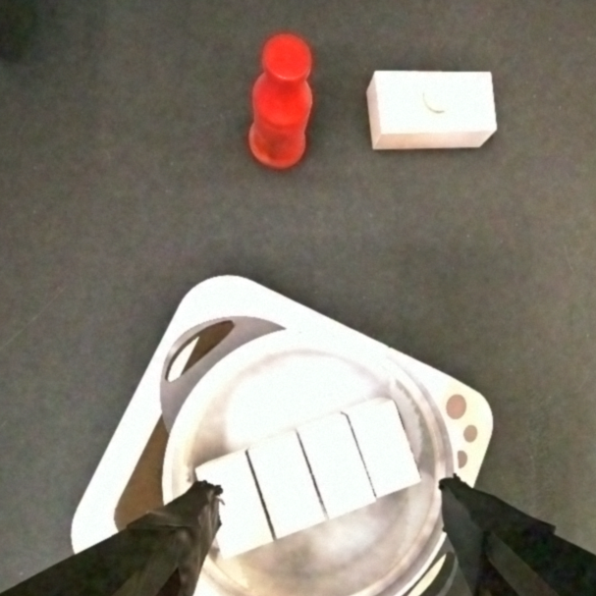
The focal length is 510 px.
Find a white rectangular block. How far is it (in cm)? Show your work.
Pixel: (433, 116)
Edge pixels: (368, 109), (494, 109)
Size in the image = 494 - 368 = 126 px
Actual size ≈ 7.3 cm
Depth = focal length * actual size / size in the image = 510 * 7.3 / 126 = 29.5 cm
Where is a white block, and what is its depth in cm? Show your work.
Pixel: (283, 478)
Edge pixels: (271, 439), (301, 530)
Size in the image = sqrt((301 - 271)^2 + (530 - 439)^2) = 96 px
Actual size ≈ 3.8 cm
Depth = focal length * actual size / size in the image = 510 * 3.8 / 96 = 20.2 cm
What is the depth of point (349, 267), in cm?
29.6
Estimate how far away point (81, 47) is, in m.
0.281
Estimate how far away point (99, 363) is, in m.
0.270
